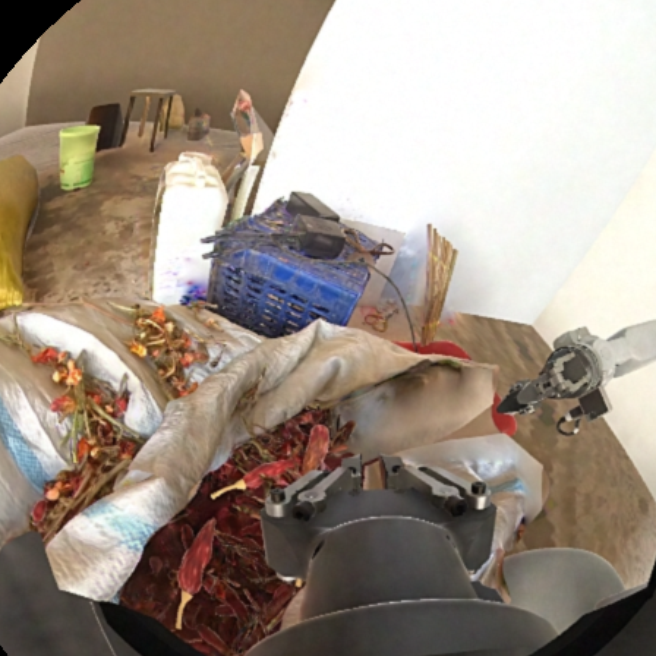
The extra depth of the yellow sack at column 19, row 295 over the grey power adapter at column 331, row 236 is 17.1 centimetres.
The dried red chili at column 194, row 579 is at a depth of 20.8 centimetres.
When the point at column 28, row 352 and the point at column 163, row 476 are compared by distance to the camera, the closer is the point at column 163, row 476.
